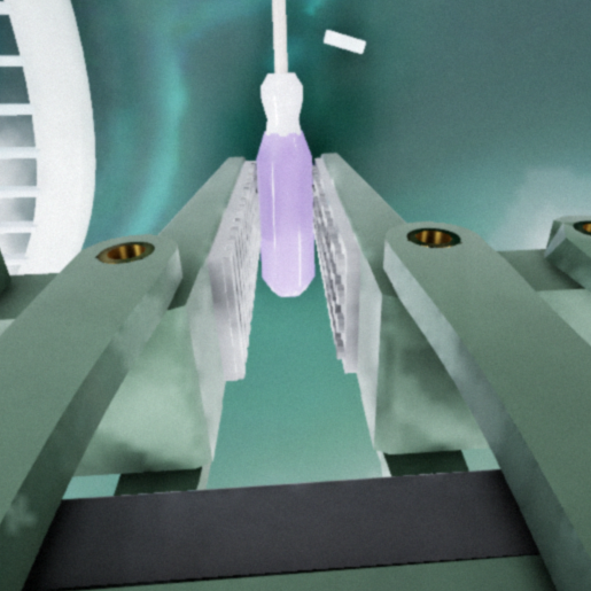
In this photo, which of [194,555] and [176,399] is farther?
[176,399]

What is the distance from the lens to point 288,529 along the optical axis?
0.025 meters

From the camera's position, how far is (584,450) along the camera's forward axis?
0.072ft

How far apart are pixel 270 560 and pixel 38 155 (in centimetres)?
11.6

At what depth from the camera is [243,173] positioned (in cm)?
10.3

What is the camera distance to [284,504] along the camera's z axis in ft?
0.085

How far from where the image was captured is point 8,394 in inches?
1.10

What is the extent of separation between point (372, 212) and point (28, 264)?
4.05 inches

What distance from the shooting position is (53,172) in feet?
0.367

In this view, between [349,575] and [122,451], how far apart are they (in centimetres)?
4.1

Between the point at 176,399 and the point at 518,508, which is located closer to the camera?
the point at 518,508

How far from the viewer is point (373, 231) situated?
0.063 metres

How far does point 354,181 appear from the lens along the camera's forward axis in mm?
89

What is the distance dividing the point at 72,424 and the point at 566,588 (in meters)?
0.028

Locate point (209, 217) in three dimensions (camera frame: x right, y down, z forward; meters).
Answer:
(-0.014, -0.013, 0.072)

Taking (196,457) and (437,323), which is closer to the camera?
(437,323)

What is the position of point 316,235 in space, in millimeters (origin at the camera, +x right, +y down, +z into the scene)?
(6, -16, 112)
